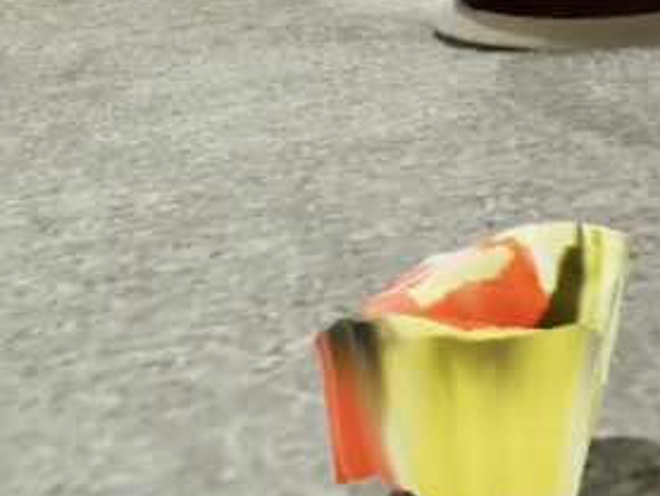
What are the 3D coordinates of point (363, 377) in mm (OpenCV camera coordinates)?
(5, 20, 198)

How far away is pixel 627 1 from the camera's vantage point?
47.1cm

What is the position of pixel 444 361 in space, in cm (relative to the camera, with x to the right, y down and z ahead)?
(1.7, 1.7, 18.3)

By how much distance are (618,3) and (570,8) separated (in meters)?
0.018

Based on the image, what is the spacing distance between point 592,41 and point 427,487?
302 millimetres

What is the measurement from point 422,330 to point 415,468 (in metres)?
0.022

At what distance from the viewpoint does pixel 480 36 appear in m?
0.486

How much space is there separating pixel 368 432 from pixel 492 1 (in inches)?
13.01

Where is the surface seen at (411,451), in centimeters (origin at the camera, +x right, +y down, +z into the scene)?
(1.3, 3.1, 19.4)

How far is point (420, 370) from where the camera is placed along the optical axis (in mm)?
187

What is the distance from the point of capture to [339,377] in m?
0.204

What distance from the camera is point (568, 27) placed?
47.1 centimetres

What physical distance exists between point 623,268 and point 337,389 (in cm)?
5.4

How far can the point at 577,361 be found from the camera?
17.9 cm

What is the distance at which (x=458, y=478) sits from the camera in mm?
189

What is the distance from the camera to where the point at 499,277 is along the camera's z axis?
0.658ft

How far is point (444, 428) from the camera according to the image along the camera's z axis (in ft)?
0.616

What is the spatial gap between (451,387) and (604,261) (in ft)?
0.125
